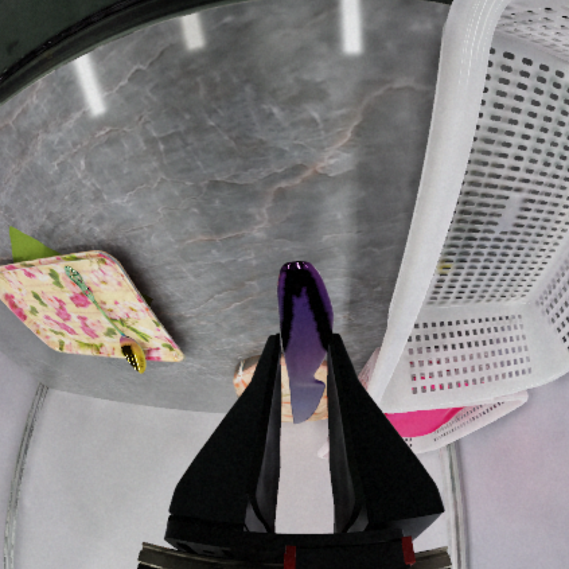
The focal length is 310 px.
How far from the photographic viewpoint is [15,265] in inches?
10.71

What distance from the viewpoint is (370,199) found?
222 mm

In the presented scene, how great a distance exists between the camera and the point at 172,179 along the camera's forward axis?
0.22 m

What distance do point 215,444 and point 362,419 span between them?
44 millimetres

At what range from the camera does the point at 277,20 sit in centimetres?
12.9

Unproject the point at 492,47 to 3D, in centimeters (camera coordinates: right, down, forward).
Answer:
(12.4, -14.8, 11.5)

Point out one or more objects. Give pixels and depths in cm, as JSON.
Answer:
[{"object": "white basket", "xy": [394, 385], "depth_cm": 28.2}, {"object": "dark purple knife", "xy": [295, 281], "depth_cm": 8.8}, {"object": "floral tray", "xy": [63, 331], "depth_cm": 40.8}, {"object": "spoon", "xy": [136, 350], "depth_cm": 40.8}]

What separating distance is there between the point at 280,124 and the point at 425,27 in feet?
0.37

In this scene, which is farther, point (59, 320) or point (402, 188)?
point (59, 320)

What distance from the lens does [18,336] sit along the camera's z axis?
47.7cm

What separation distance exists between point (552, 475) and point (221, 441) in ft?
1.43

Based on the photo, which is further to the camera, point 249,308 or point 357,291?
point 249,308

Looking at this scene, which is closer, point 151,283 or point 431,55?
point 431,55

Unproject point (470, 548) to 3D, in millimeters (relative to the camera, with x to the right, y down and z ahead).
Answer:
(354, 518, 355)

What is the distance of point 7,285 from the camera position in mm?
326

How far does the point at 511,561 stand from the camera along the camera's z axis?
0.752 feet

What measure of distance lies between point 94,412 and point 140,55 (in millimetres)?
885

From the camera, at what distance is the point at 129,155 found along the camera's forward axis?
0.20 m
